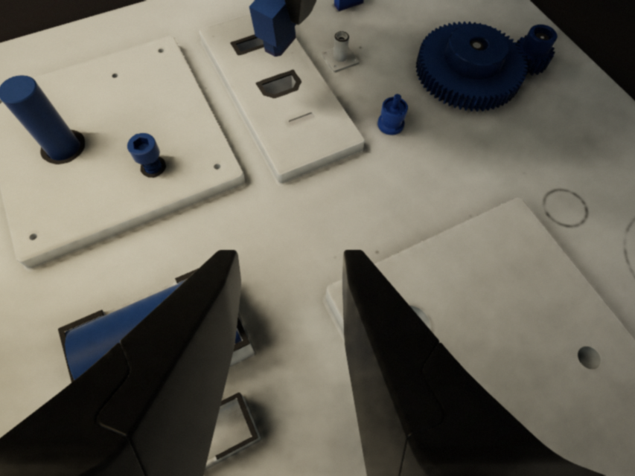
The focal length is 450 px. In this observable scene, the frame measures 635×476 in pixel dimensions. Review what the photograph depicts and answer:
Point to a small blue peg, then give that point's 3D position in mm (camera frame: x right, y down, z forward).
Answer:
(395, 105), at (41, -69, 236)

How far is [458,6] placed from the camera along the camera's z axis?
29.7 centimetres

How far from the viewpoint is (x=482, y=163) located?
242 millimetres

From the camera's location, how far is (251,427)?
0.558 ft

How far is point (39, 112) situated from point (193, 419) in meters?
0.184

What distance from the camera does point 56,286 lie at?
0.207 metres

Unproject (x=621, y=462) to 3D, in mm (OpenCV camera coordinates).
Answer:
(112, 83, 167)

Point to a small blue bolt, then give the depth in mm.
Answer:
(144, 155), 208 mm

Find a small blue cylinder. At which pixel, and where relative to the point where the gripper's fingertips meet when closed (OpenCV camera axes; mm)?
(11, 91), offset (-125, -70, 90)

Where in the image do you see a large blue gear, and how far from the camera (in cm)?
(453,58), 25.2 cm

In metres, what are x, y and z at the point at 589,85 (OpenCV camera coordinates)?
(0.162, -0.090, 0.268)

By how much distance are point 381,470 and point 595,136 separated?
0.822ft

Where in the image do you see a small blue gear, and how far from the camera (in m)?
(535, 53), 0.261 m

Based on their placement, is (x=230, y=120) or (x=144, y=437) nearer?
(x=144, y=437)

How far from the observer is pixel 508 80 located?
0.255 m

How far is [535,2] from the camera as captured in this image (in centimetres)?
31.0

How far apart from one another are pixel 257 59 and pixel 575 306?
8.19 inches

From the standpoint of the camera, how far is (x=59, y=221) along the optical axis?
8.33 inches

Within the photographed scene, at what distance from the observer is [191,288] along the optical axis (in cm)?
8.4

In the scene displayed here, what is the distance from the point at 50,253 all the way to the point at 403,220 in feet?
0.550

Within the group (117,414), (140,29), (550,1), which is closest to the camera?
(117,414)

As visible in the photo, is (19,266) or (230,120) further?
(230,120)
